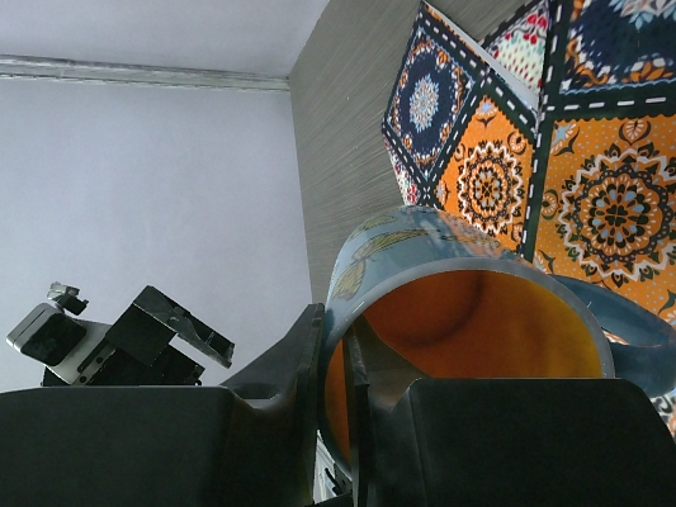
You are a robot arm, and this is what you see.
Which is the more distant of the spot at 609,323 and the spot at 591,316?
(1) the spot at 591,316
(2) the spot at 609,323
(2) the spot at 609,323

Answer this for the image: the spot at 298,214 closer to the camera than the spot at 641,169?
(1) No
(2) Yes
(1) No

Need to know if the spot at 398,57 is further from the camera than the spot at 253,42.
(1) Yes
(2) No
(2) No

